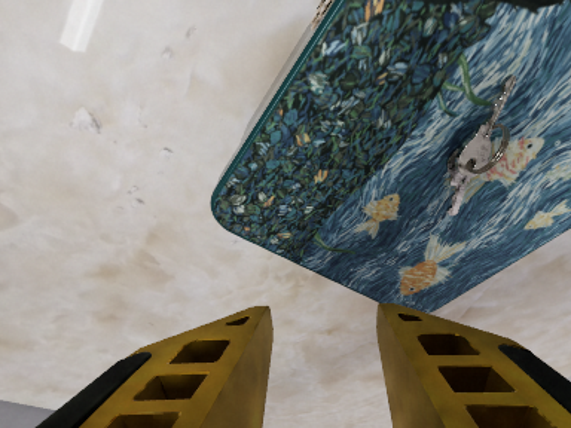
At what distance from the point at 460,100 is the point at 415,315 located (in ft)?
0.212

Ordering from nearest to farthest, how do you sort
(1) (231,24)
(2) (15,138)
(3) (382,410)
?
(1) (231,24) → (2) (15,138) → (3) (382,410)

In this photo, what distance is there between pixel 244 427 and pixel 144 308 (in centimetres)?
25.3

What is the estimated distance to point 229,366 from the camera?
2.39 inches

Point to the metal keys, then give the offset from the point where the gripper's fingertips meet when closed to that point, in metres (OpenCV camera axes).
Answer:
[458, 162], offset (0.042, -0.050, -0.008)

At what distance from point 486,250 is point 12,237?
0.307m

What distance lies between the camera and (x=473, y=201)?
10.4cm

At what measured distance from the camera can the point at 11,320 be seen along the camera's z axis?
304mm

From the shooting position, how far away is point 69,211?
0.218 meters

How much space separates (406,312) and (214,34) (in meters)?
0.147

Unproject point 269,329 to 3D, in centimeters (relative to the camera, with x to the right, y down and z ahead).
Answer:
(-0.4, 3.6, 9.2)

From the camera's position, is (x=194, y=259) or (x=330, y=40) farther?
(x=194, y=259)

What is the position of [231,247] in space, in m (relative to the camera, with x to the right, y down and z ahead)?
(-0.040, 0.026, 0.232)

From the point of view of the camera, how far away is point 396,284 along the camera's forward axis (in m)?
0.136

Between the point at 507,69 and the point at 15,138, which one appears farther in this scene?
the point at 15,138

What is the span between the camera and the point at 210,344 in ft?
0.241

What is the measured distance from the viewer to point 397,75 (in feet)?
0.262

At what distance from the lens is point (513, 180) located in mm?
98
